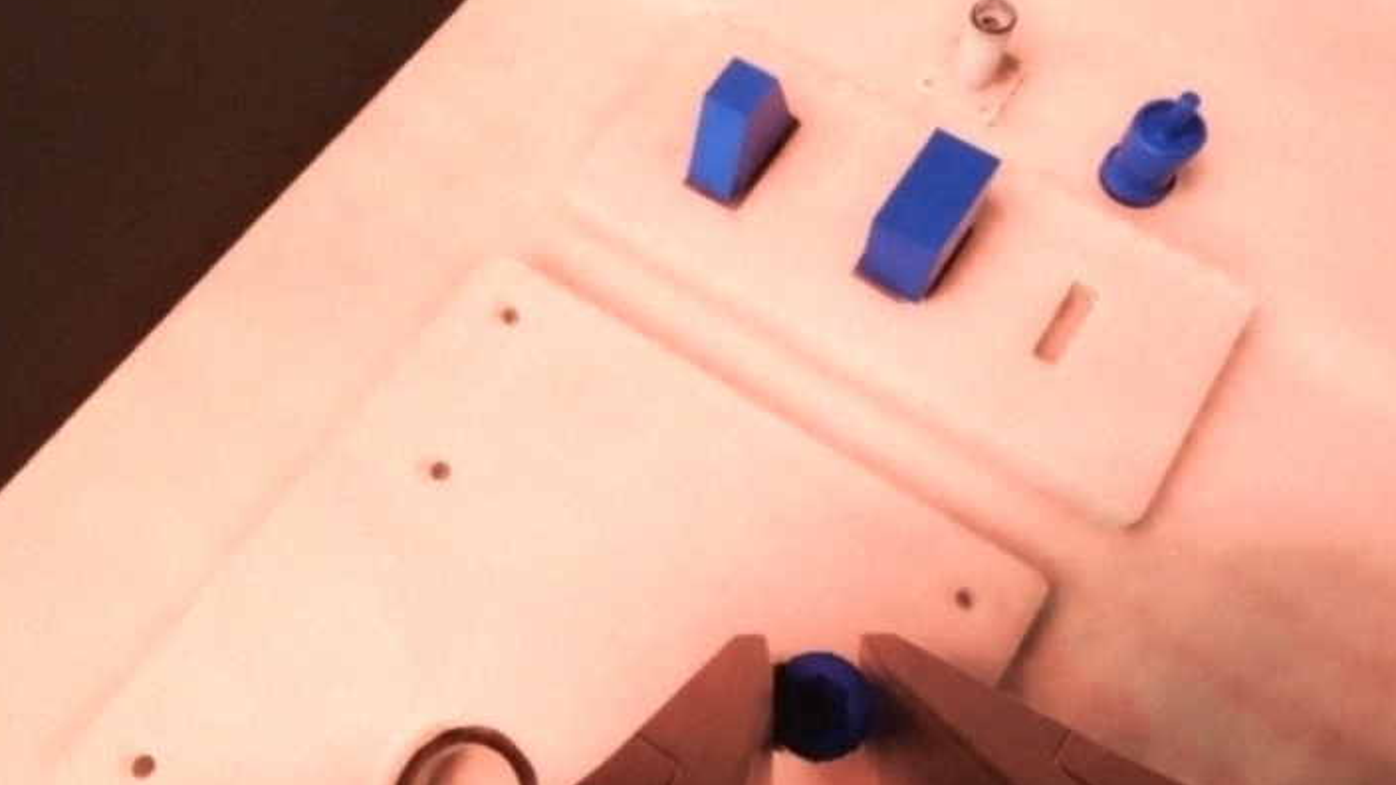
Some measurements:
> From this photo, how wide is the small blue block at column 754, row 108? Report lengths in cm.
2.3 cm.
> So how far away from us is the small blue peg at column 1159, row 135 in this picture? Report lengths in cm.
15.4 cm.
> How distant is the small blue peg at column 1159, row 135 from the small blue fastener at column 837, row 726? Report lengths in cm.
12.2 cm.
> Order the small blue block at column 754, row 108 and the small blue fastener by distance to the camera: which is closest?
The small blue fastener.
